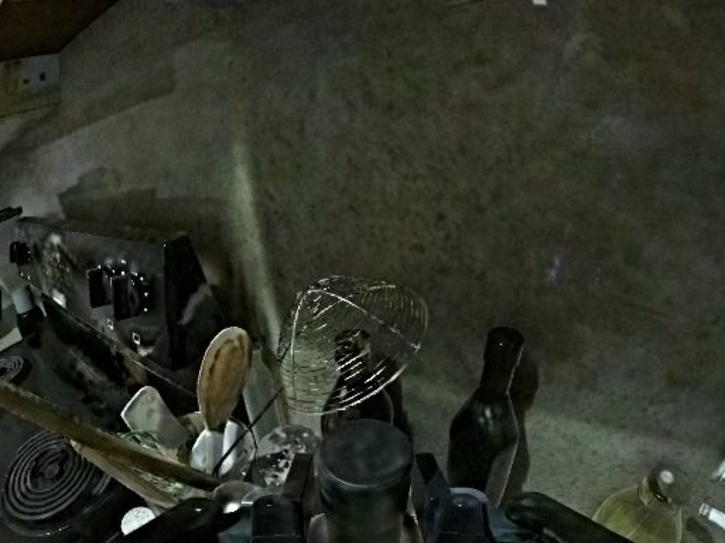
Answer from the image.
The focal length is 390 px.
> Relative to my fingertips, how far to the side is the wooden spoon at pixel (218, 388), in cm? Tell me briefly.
My estimate is 12.1 centimeters to the left.
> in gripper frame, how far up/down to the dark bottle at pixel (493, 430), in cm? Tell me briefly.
Shift 4.3 centimeters down.
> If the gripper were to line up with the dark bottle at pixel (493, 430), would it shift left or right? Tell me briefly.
Right.
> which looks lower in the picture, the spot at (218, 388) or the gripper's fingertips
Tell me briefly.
In the picture, the gripper's fingertips appear lower than the spot at (218, 388).
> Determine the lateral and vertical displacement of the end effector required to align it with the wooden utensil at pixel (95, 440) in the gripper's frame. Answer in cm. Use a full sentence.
The gripper should go 16.5 centimeters to the left and 1.7 centimeters down.
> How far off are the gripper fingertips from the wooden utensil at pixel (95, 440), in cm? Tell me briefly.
It measures 17.4 centimeters.
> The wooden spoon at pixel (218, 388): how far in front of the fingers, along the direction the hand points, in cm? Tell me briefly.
About 17.5 centimeters, forward only.
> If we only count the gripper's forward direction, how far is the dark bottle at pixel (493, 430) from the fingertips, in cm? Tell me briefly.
Roughly 16.4 centimeters.
